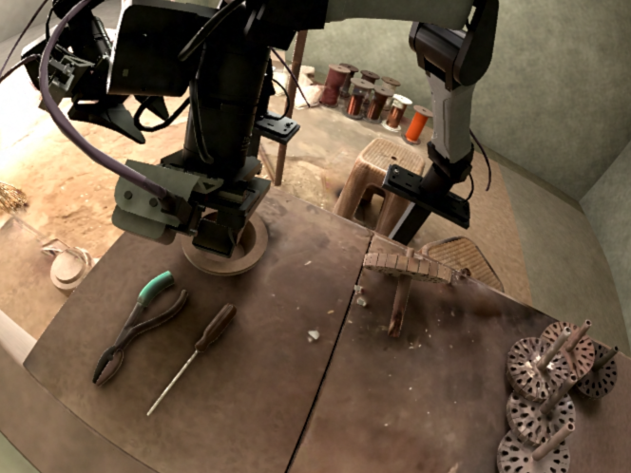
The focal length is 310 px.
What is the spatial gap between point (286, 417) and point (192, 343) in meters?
0.14

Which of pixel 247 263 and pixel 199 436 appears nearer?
pixel 199 436

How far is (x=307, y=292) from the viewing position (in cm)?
43.6

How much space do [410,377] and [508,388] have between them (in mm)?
193

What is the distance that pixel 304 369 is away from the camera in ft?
1.20

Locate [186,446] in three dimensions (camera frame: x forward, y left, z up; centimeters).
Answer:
(27.1, 14.2, -23.0)

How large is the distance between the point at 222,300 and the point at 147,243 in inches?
5.70

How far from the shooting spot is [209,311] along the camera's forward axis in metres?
0.38

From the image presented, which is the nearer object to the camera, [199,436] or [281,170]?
[199,436]

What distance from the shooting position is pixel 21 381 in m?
0.24

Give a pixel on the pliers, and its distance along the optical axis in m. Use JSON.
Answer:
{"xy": [117, 355], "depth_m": 0.300}

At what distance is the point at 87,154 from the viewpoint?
0.13m

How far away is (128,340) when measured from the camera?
319 mm

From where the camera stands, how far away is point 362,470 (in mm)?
296

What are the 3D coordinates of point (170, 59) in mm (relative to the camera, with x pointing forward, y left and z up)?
(171, 97, 117)

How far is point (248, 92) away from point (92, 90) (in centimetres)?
25.3

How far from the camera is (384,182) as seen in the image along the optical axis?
630 mm

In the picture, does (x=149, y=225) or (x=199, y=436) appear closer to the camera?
(x=149, y=225)
